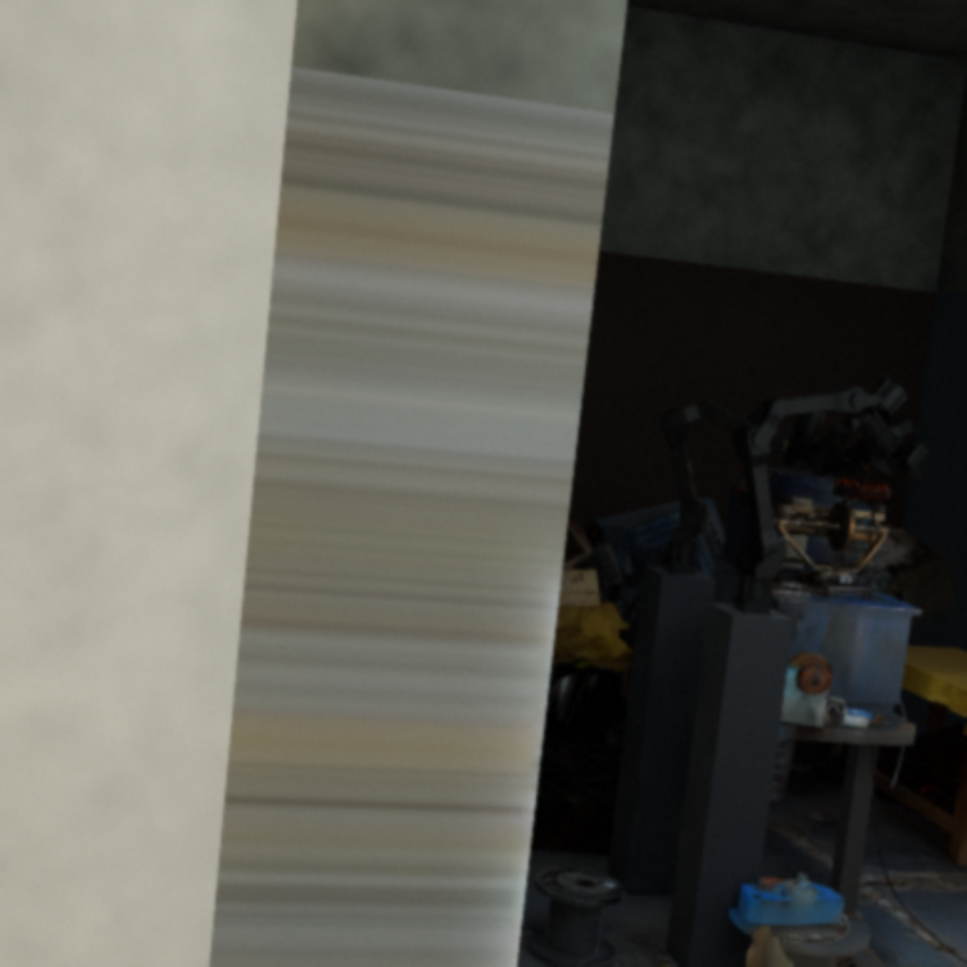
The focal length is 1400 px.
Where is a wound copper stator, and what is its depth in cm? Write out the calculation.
Pixel: (854, 491)
Opposite edges: (833, 488), (889, 488)
Apparent span = 889 - 833 = 56 px
Real span: about 12.9 cm
Distance from the camera = focal length * real span / apparent span = 1400 * 12.9 / 56 = 322.5 cm
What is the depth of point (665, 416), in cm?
347.7
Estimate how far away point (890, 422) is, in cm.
315.3
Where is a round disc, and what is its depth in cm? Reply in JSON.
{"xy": [843, 524], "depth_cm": 344.9}
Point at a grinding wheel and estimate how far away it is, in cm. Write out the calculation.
Pixel: (816, 673)
Opposite edges: (802, 653), (822, 692)
Apparent span = sqrt((822 - 802)^2 + (692 - 653)^2) = 44 px
Real span: about 9.7 cm
Distance from the camera = focal length * real span / apparent span = 1400 * 9.7 / 44 = 308.6 cm
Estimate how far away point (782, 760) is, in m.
4.44
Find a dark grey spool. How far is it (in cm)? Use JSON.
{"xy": [567, 909], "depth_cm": 305.8}
